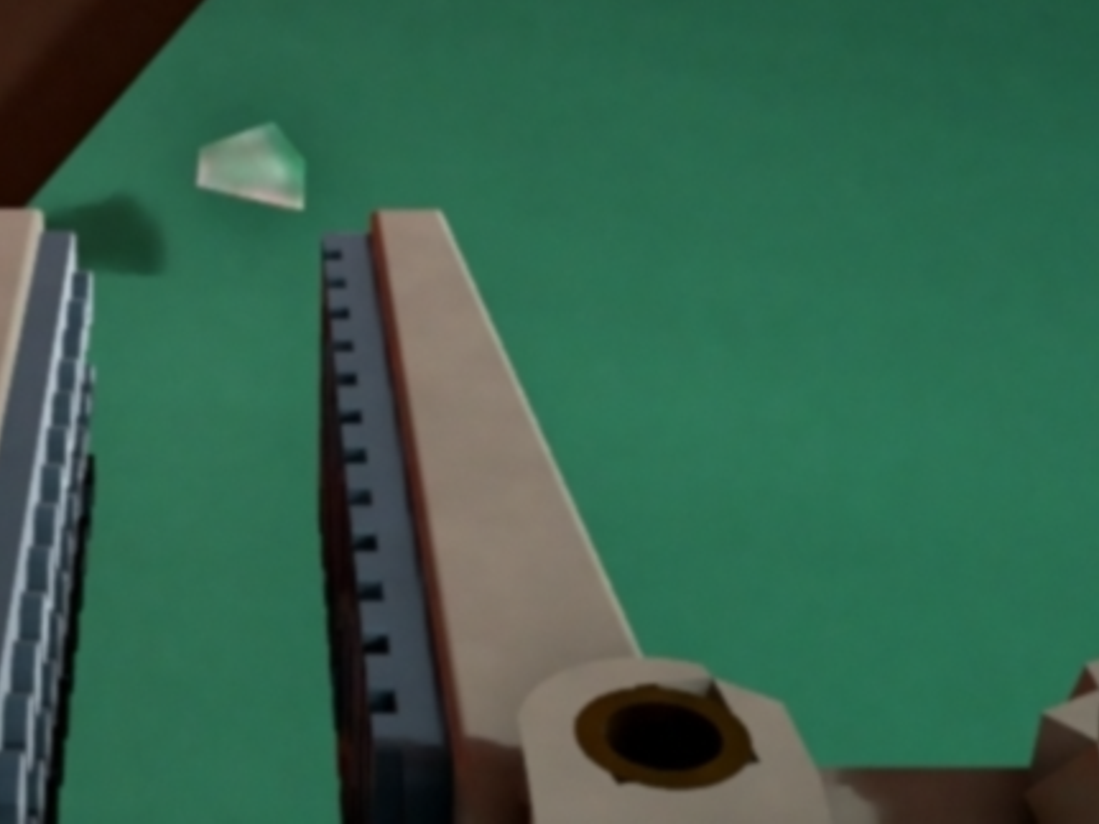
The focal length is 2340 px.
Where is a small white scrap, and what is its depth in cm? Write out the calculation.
Location: (248, 174)
Edge pixels: (199, 161), (302, 168)
Apparent size = √((302 - 199)² + (168 - 161)²) = 103 px
Actual size ≈ 1.0 cm
Distance from the camera = focal length × actual size / apparent size = 2340 × 1.0 / 103 = 22.7 cm
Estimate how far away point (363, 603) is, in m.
0.10
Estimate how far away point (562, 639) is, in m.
0.10
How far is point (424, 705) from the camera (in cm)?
9.2
